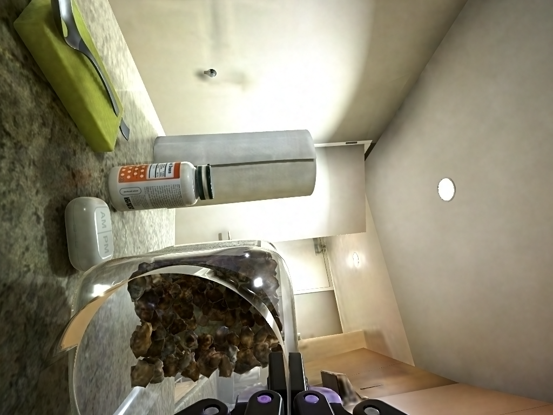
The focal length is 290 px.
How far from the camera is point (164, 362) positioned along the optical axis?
0.241 meters

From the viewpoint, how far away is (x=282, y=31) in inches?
64.91

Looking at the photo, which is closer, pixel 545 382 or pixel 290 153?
pixel 290 153

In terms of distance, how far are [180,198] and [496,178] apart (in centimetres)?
179.5

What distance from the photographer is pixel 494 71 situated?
4.956 feet

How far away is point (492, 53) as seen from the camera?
4.966 ft

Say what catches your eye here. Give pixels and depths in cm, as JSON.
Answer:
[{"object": "metal spoon", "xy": [62, 9], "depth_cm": 21.2}, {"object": "white pill box", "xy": [85, 219], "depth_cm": 22.0}]

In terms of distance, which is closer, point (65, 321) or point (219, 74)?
point (65, 321)

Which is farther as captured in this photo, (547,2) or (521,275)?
(521,275)

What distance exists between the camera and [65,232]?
223 millimetres

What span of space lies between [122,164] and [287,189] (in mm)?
283

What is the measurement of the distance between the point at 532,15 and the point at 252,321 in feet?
6.043

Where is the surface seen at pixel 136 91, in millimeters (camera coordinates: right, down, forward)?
(-206, -171, 426)

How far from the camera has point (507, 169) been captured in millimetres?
1489

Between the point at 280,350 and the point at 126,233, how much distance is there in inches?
8.70

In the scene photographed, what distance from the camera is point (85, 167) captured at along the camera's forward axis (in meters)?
0.261

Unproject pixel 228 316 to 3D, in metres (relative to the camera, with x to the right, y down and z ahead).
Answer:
(-0.045, 0.103, 0.271)

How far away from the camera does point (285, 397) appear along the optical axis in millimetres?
106
